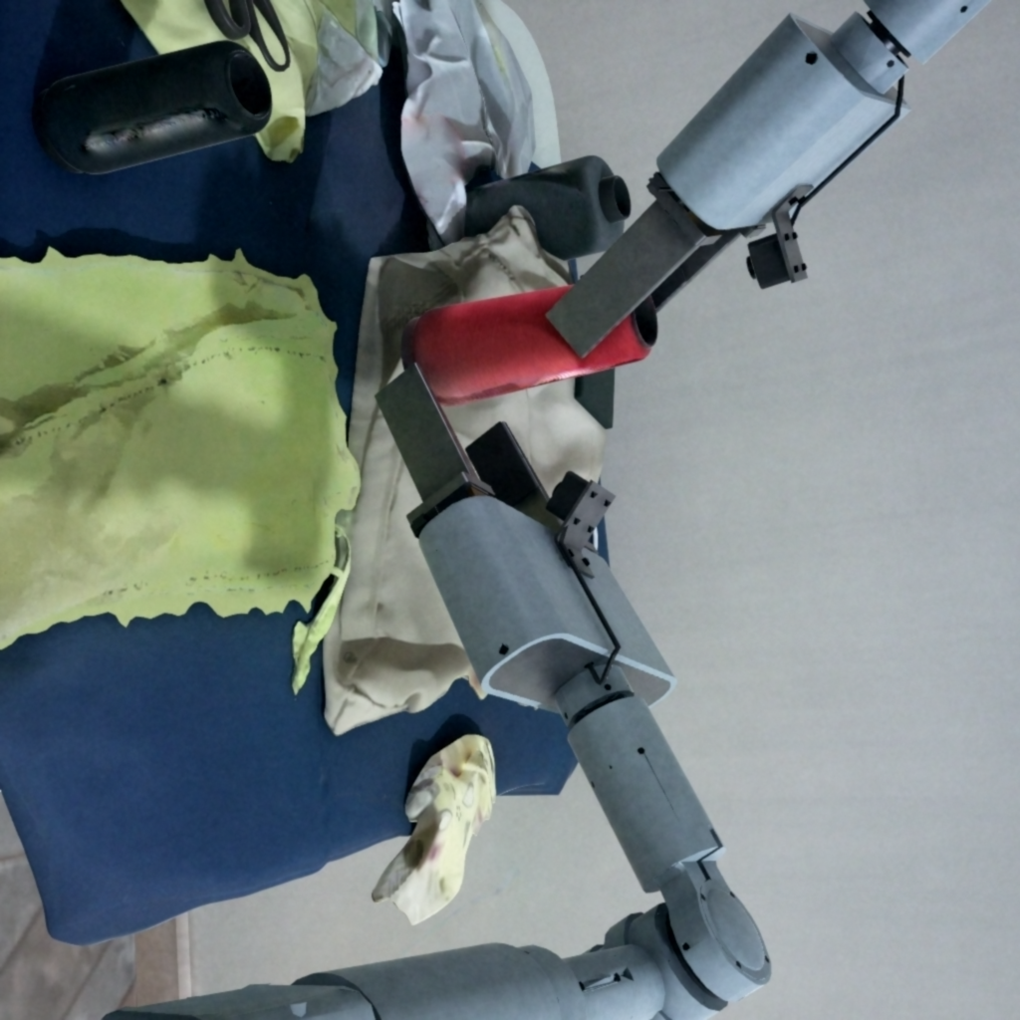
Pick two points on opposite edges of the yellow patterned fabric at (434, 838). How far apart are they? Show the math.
Real size ≈ 13.8 cm
Endpoints: (403, 912), (479, 736)
Apparent size = √((479 - 403)² + (912 - 736)²) = 192 px
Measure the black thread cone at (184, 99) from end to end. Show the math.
Real size ≈ 12.9 cm
Endpoints: (37, 137), (268, 79)
Apparent size = √((268 - 37)² + (137 - 79)²) = 238 px
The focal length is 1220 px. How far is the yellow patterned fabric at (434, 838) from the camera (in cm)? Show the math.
Depth = focal length · real size / apparent size = 1220 · 13.8 / 192 = 87.7 cm
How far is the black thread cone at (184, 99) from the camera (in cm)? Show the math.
Depth = focal length · real size / apparent size = 1220 · 12.9 / 238 = 66.1 cm
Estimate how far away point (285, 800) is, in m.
0.76
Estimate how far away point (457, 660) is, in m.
0.82
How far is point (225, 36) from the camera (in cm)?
76.1
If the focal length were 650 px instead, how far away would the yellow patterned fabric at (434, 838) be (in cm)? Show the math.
Depth = focal length · real size / apparent size = 650 · 13.8 / 192 = 46.7 cm
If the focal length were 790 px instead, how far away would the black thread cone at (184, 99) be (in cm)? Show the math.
Depth = focal length · real size / apparent size = 790 · 12.9 / 238 = 42.8 cm
